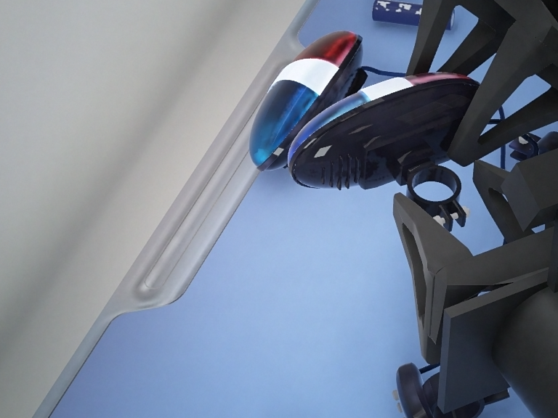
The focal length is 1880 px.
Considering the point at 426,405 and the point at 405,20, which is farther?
the point at 405,20

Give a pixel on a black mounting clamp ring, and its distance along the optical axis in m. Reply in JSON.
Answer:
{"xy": [431, 173], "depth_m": 0.911}

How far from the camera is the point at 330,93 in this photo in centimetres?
106.2

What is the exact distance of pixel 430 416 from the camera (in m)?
0.915

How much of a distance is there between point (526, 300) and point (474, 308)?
2.7 centimetres

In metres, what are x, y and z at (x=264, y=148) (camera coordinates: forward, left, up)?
(1.050, 0.008, 0.034)

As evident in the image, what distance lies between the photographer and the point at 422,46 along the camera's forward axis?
940mm

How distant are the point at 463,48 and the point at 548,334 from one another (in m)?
0.212

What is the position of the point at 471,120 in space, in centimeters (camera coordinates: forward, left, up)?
(91.2, -9.3, 4.3)

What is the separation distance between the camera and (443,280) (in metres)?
0.819

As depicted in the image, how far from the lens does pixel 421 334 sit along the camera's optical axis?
86.5 cm

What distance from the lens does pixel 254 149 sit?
1056 mm

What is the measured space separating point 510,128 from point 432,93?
0.044 meters

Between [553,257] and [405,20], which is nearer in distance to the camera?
[553,257]

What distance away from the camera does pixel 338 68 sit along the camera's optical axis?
106.9 centimetres

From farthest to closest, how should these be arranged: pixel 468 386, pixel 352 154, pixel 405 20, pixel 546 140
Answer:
pixel 405 20, pixel 546 140, pixel 352 154, pixel 468 386

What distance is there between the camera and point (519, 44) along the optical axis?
0.886 metres

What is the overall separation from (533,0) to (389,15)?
0.871 feet
